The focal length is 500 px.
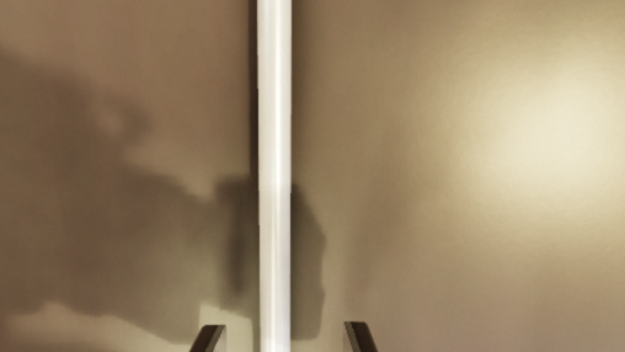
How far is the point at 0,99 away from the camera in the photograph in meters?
0.148

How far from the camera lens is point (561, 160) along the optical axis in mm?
161

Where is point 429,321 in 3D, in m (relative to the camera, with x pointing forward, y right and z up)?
(0.171, 0.040, -0.049)

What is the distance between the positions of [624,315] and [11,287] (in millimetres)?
205

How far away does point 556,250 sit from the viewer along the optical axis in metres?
0.168

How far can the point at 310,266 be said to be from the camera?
0.165 m

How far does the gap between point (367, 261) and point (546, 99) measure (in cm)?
7.6

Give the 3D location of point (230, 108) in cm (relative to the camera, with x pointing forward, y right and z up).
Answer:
(15.2, -2.5, 2.1)

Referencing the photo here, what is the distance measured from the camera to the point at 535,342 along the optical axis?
175 mm

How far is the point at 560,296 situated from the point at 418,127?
76 millimetres

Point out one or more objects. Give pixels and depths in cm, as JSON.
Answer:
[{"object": "long straight rod", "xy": [276, 184], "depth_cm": 14.8}]

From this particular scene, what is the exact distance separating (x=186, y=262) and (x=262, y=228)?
0.030 meters

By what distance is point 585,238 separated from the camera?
167mm

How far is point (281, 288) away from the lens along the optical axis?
156mm

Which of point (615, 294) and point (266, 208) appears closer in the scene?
point (266, 208)

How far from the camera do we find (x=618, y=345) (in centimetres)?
17.7
